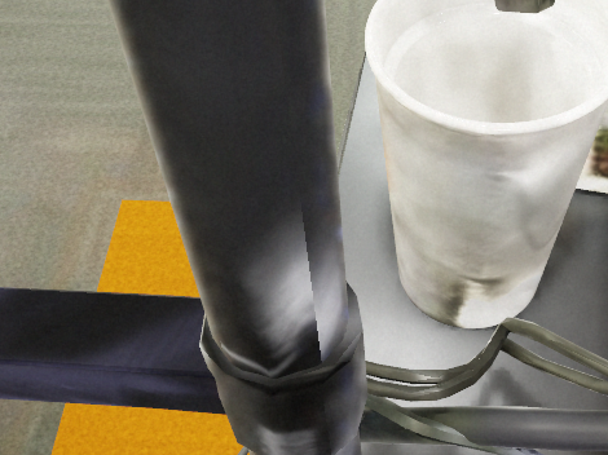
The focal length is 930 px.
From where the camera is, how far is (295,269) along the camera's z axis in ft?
0.540

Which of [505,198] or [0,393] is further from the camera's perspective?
[505,198]

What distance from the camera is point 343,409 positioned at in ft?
0.690

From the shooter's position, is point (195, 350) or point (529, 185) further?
point (529, 185)

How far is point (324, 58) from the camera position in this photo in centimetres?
13.8

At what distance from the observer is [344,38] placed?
1808 mm

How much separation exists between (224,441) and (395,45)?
1.047 meters

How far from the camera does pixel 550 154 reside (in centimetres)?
31.6

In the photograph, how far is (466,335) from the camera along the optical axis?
0.422 meters

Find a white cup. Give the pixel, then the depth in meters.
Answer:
[492,82], 0.386 meters

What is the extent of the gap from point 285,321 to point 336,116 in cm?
152.5

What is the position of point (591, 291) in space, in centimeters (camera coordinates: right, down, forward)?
(13.3, 3.0, 43.0)

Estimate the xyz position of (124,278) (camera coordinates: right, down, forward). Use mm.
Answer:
(-288, 82, 1505)

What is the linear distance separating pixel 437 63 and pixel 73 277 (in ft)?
4.023

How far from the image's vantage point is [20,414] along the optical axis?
1.374 m

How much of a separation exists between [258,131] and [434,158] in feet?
0.647

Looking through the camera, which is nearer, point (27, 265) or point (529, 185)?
point (529, 185)

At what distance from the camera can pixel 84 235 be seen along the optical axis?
5.134ft
